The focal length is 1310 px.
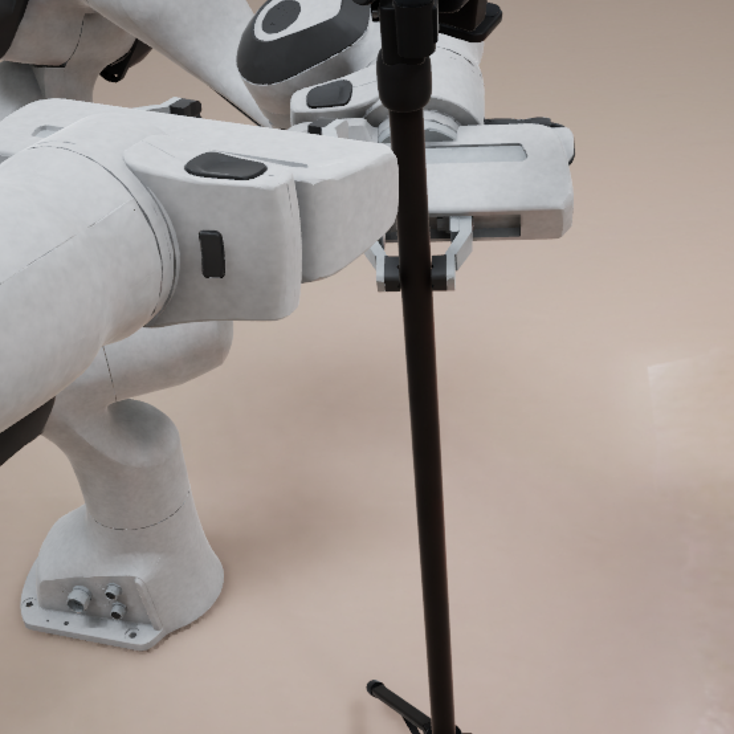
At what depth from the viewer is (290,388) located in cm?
173.1

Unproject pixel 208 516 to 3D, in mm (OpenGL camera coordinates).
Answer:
(-188, -177, -1550)

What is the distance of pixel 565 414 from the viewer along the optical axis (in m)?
1.65

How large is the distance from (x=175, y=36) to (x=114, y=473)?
0.44 m

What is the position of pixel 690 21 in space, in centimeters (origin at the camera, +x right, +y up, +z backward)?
(63.3, 67.4, -255.4)

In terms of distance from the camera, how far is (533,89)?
7.785 ft

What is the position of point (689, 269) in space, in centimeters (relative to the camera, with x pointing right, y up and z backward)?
(46.5, 14.0, -188.2)

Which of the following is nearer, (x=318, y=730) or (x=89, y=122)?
(x=89, y=122)

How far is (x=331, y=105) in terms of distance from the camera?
0.87 meters

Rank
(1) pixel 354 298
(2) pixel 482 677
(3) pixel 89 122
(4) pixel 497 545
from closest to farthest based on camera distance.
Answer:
(3) pixel 89 122 < (2) pixel 482 677 < (4) pixel 497 545 < (1) pixel 354 298

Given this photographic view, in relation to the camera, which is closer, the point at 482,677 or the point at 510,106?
the point at 482,677

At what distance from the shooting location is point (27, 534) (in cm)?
154.8

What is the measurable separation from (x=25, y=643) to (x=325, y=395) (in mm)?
508

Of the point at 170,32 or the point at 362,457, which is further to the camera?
the point at 362,457

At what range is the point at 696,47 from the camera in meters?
2.46

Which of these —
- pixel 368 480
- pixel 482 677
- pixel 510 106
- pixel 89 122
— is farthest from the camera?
pixel 510 106

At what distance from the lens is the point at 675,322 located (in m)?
1.78

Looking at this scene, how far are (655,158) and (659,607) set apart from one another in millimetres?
976

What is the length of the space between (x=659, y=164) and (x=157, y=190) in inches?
67.39

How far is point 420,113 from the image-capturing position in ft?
2.47

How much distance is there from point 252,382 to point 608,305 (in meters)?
0.51

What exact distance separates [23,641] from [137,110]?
919 mm

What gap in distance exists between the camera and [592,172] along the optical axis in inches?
83.47
